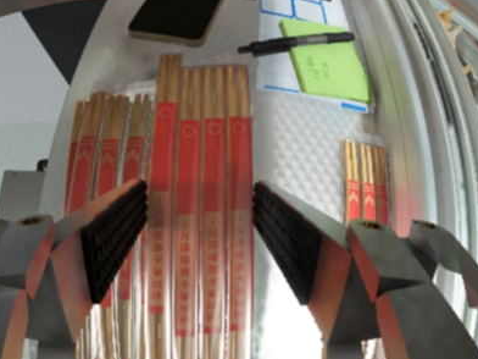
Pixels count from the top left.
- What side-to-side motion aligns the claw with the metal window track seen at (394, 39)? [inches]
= right by 7.3
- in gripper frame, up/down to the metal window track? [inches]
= up by 5.6
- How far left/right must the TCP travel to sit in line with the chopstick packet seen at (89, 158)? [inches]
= left by 2.8
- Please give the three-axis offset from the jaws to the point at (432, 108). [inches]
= right by 7.5; up by 2.8; forward by 1.8
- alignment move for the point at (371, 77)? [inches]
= right by 7.0; up by 4.2
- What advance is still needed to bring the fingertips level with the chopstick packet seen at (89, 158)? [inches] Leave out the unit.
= 1.7
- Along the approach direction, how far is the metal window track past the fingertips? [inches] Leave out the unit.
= 3.5
